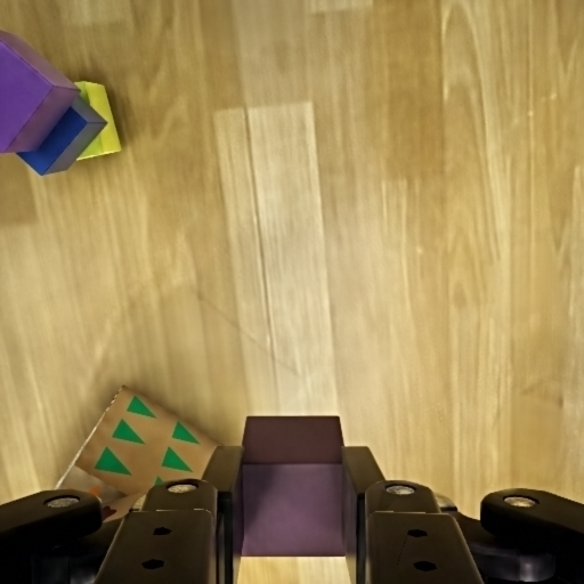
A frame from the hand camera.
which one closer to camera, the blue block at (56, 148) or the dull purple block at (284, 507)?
The dull purple block

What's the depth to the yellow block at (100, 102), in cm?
~23.7 cm

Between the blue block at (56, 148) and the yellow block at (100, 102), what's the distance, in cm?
~4.3 cm

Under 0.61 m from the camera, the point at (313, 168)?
Yes

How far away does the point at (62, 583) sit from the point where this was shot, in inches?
~3.7 in

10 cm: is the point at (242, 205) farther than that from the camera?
Yes

